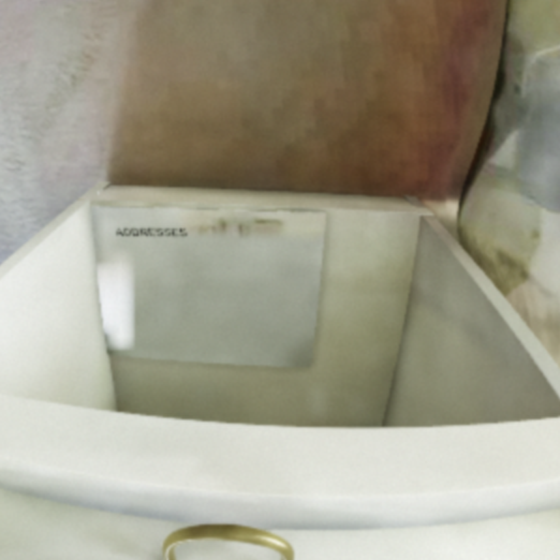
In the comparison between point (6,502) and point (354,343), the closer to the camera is point (6,502).
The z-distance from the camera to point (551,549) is 188 mm.
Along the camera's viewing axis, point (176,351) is 643 mm out.
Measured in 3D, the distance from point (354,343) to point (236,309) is 164 mm.
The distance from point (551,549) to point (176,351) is 529 mm.
